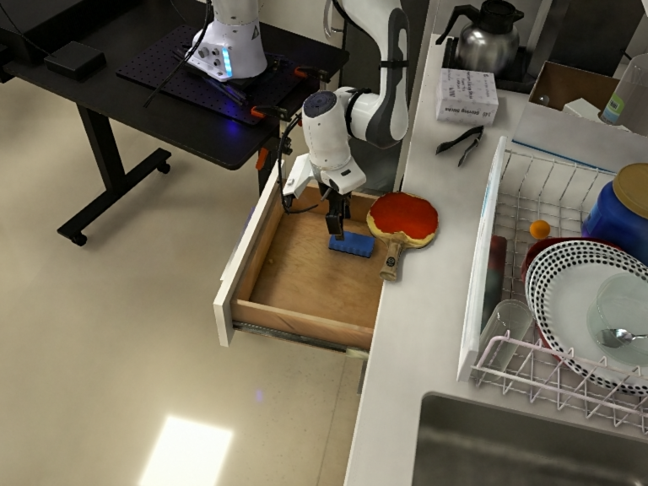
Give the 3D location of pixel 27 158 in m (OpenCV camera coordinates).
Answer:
(-1.376, -0.393, 2.537)

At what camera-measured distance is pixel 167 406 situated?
1.78 metres

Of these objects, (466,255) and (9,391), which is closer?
(466,255)

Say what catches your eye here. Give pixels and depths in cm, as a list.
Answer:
- dinner plate [555,249]: 102.1 cm
- white printed packet [456,100]: 137.5 cm
- foam block [355,247]: 131.0 cm
- white dish rack [480,267]: 92.8 cm
- red paddle [396,231]: 113.9 cm
- steel coffee carafe [485,45]: 147.2 cm

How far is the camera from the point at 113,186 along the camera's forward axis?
2.23 m

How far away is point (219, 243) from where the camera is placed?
2.25 m

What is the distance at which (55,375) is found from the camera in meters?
1.83

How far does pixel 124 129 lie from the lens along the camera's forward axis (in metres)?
2.71

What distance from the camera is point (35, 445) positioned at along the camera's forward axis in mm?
1677

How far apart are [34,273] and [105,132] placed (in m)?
0.61

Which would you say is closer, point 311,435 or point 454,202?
point 454,202

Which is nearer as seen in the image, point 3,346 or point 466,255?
point 466,255

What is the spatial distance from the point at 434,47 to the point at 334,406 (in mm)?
1182

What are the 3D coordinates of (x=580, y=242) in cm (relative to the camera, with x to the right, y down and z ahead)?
(48.4, -0.1, 103.1)

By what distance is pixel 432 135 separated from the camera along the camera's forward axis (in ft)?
4.53

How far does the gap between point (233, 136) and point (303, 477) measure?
40.47 inches

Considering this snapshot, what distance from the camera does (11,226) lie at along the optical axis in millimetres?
2257

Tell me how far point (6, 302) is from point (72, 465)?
0.71 meters
